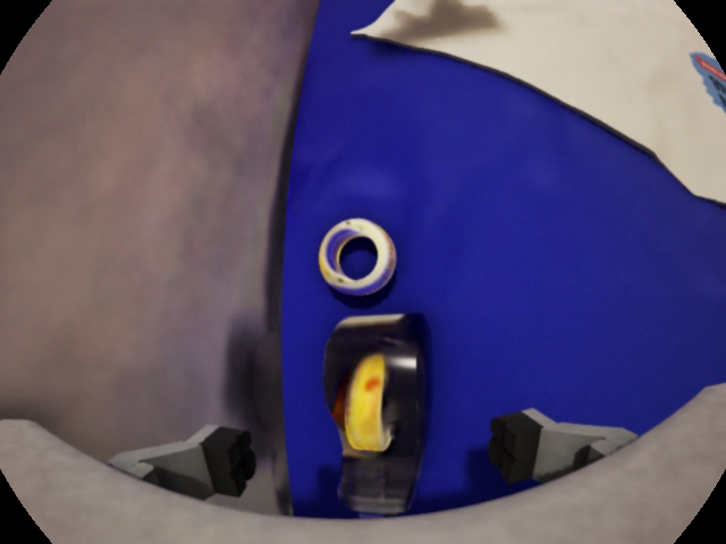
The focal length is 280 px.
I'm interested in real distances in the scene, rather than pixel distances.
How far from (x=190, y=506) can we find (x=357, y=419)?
82 mm

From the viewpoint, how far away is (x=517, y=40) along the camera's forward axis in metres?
0.141

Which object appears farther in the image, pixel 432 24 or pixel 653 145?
pixel 432 24

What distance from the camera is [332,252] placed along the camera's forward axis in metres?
0.155

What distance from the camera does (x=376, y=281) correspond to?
0.483 feet

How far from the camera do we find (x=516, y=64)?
0.141 metres

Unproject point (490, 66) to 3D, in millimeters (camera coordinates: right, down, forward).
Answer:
(88, -141, 146)

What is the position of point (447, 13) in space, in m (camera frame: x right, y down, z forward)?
(0.069, -0.211, 0.156)

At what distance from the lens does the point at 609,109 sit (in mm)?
121

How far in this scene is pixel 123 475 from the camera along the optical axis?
0.029m

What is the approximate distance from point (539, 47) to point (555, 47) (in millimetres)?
15

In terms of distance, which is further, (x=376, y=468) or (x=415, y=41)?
(x=415, y=41)

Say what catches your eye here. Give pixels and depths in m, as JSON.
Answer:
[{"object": "black tape dispenser", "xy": [371, 358], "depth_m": 0.120}]

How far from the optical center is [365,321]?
0.141 metres

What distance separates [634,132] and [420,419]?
232 mm

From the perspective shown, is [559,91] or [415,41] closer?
[559,91]

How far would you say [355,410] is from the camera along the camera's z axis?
0.103 metres

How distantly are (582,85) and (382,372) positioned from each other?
0.750 ft
